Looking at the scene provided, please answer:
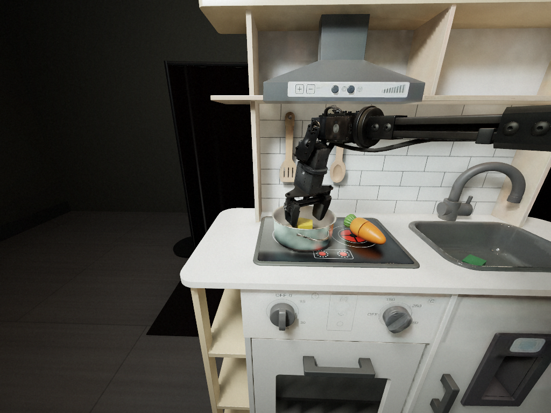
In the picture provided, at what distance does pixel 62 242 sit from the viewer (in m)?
1.50

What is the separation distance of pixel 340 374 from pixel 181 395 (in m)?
0.58

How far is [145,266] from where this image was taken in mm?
1249

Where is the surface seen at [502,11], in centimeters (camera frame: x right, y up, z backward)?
(36.9, 31.8, -35.8)

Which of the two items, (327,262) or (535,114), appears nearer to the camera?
(535,114)

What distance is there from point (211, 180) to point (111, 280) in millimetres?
735

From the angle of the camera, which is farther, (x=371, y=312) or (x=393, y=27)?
(x=393, y=27)

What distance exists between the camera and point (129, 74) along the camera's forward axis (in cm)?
158.1

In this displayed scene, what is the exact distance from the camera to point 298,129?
504mm

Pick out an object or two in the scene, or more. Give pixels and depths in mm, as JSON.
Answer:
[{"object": "wooden spoon", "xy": [338, 169], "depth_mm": 518}, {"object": "faucet", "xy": [445, 209], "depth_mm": 518}, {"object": "carrot", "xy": [372, 230], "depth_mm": 410}, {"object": "wooden slotted spatula", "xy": [289, 150], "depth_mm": 499}, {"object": "dial knob", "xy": [396, 318], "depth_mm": 338}, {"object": "tap spout", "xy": [514, 196], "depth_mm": 476}]

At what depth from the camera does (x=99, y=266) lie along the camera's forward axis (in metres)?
1.25

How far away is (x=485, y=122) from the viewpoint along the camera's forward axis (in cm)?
17.2

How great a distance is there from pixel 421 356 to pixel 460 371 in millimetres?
72

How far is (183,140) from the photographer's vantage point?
118.7 cm

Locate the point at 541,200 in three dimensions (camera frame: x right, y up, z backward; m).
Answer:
(1.499, 0.035, -1.245)

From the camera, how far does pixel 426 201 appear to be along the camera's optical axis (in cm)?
55.5

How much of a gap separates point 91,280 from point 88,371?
21.85 inches
